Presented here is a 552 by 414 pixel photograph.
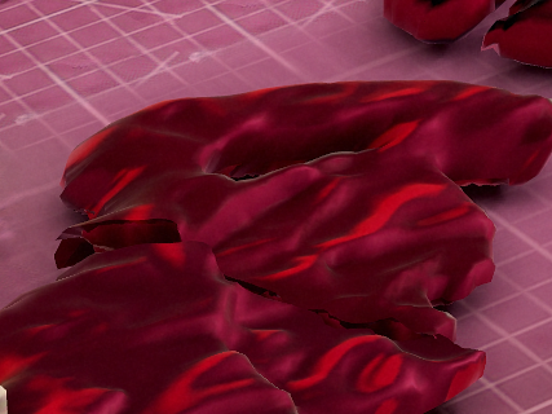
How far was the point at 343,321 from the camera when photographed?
1.803 ft

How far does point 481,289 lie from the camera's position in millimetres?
578

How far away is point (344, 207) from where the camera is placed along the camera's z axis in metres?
0.587

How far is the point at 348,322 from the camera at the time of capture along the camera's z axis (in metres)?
0.549

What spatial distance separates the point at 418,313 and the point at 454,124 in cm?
7.0

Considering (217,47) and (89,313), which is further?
(217,47)

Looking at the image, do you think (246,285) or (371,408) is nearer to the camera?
(371,408)

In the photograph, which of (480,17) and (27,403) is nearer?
(27,403)

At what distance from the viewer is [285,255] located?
57.2 centimetres

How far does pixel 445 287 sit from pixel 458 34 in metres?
0.120

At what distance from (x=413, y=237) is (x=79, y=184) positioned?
3.44 inches

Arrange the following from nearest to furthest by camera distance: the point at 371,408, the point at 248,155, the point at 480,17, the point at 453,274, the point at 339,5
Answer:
1. the point at 371,408
2. the point at 453,274
3. the point at 248,155
4. the point at 480,17
5. the point at 339,5

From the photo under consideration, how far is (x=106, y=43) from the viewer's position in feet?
2.305

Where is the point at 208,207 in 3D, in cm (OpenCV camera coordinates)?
(-1.5, 0.0, 58.0)

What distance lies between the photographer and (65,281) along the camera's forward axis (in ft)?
1.834

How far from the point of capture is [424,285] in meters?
0.558

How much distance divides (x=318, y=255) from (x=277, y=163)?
0.177 ft

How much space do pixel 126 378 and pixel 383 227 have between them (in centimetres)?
7.8

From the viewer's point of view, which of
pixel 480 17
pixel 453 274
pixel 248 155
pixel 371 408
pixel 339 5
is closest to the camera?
pixel 371 408

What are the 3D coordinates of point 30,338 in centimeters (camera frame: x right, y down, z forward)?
(-5.0, 2.7, 53.9)

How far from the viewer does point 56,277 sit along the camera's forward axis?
1.980ft

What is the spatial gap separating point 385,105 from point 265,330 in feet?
0.271

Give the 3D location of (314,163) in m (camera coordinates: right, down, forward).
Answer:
(0.009, -0.010, 0.597)
